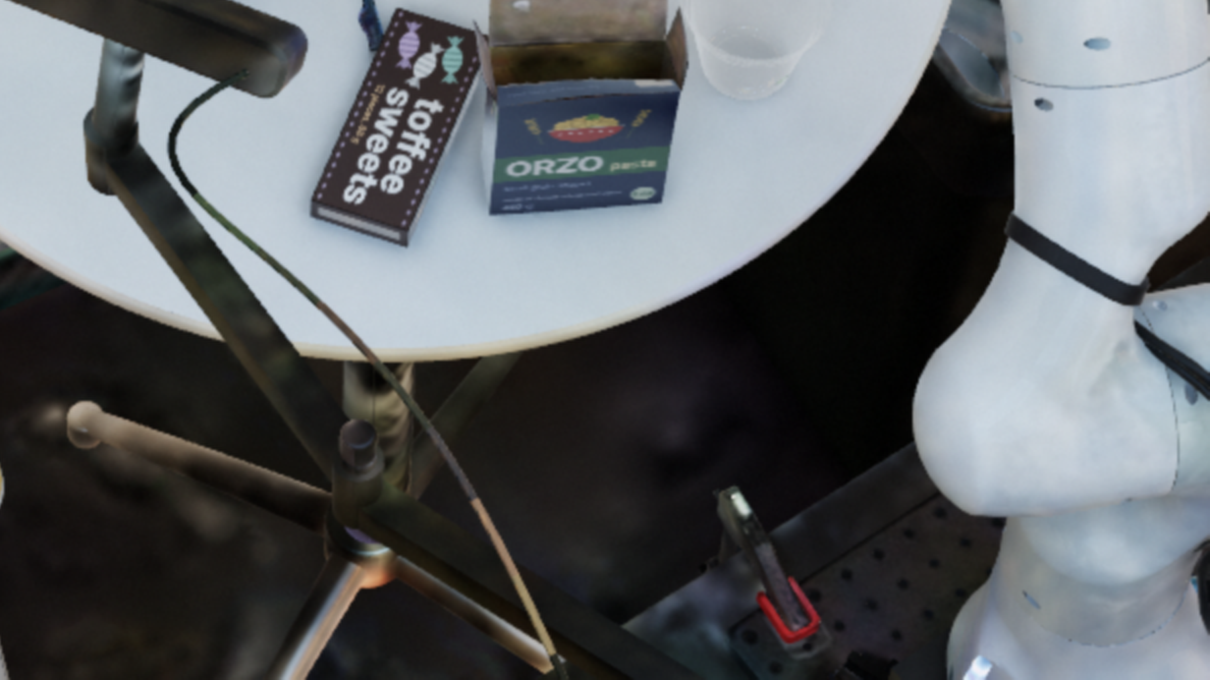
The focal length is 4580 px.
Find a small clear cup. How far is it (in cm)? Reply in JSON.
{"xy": [744, 33], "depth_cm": 291.6}
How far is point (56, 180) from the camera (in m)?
2.84
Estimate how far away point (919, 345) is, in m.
3.65
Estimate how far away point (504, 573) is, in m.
2.25
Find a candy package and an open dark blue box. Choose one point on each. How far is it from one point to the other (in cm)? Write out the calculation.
Candy package: at (408, 159), depth ≈ 283.0 cm
Open dark blue box: at (620, 86), depth ≈ 272.5 cm
Gap across the image ≈ 13.6 cm
Depth gap = 283.0 - 272.5 = 10.5 cm
Straight-line distance = √(gap across the image² + depth gap²) = √(13.6² + 10.5²) = 17.2 cm
